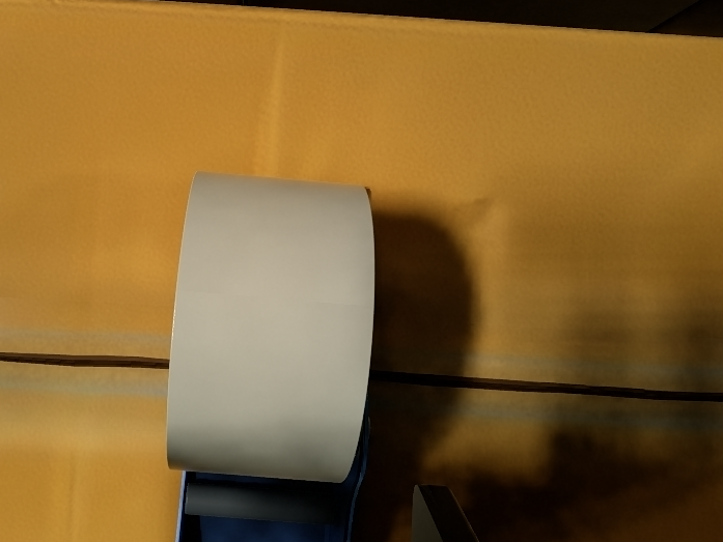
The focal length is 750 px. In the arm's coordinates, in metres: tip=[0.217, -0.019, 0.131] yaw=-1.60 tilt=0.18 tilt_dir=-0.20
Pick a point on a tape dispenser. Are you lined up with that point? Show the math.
Tape dispenser: pixel (306, 436)
Going straight down, the gripper lands at: (203, 460)
Error right in the picture: about 0.026 m
Error up in the picture: about 0.008 m
Picture right, in the arm's axes = (cos(yaw), sin(yaw)) = (cos(-1.60), sin(-1.60)) = (-0.029, -1.000)
Picture up, in the arm's axes = (-sin(yaw), cos(yaw)) = (1.000, -0.029)
Move = error right * picture right + error up * picture up = 0.026 * (-0.029, -1.000) + 0.008 * (1.000, -0.029) = (0.007, -0.026) m
Target = tip + move = (0.217, -0.019) + (0.007, -0.026) = (0.224, -0.045) m
Length of the move = sqrt(0.007^2 + (-0.026)^2) = 0.027 m
Lined up (within 0.02 m)? 0.027 >= 0.02, so no
